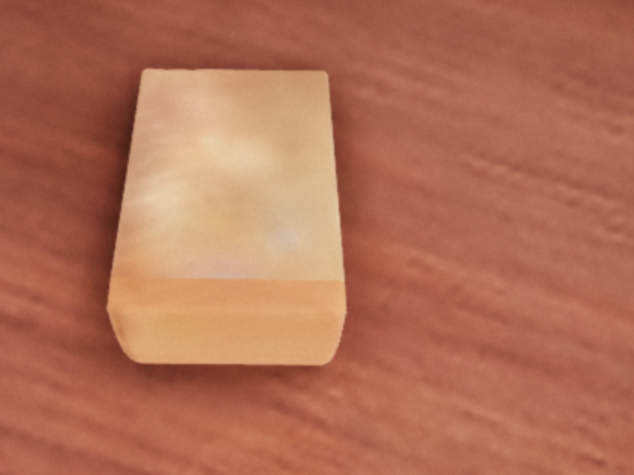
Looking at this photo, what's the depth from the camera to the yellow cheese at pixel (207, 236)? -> 145 mm
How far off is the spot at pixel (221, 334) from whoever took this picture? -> 142 mm
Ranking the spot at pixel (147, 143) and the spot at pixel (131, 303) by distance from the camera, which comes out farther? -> the spot at pixel (147, 143)
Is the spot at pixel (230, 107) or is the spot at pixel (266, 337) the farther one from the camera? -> the spot at pixel (230, 107)
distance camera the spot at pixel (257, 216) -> 148 mm
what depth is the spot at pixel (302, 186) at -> 152 mm
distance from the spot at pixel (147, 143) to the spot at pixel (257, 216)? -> 26 mm
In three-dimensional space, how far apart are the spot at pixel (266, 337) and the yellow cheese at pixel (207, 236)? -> 20 mm
